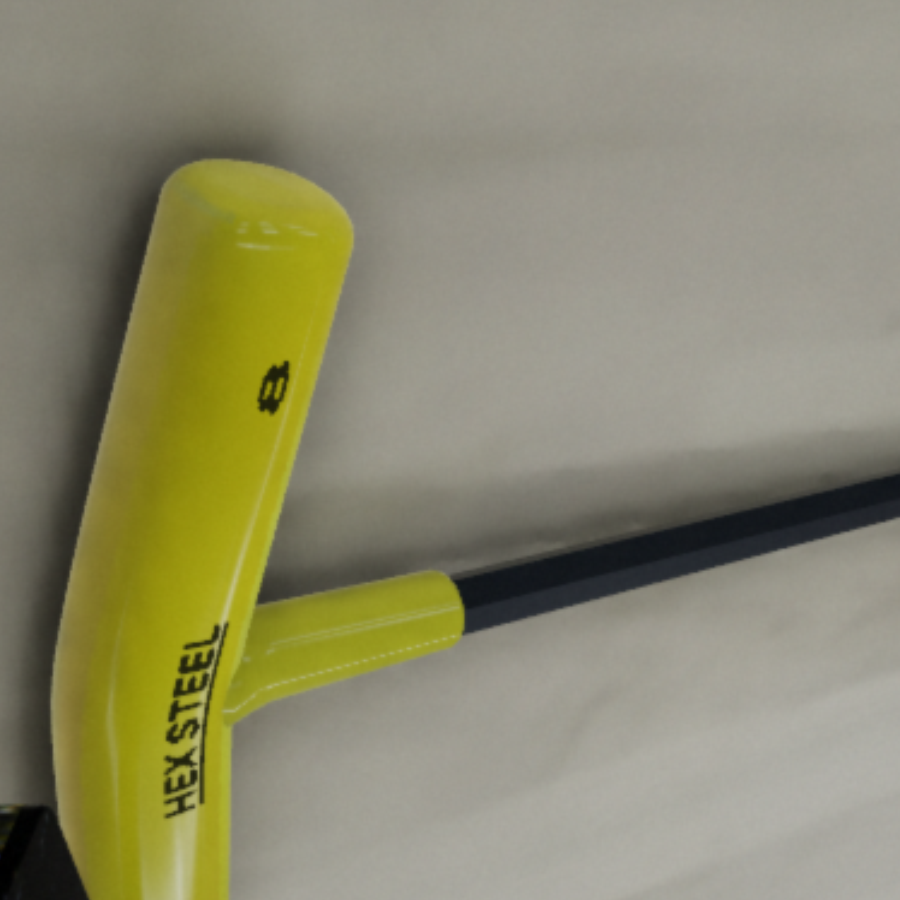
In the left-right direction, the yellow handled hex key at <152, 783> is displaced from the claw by 0.062 meters to the left.
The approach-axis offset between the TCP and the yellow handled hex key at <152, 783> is 0.038 meters.
